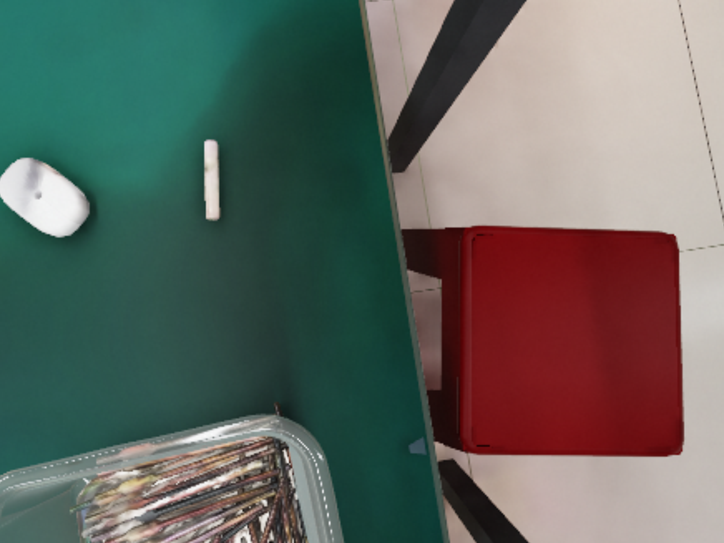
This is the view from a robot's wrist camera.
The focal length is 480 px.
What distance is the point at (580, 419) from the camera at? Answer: It's about 493mm away.
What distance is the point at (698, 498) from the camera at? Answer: It's about 1004mm away.
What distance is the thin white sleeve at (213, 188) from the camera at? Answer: It's about 195mm away.
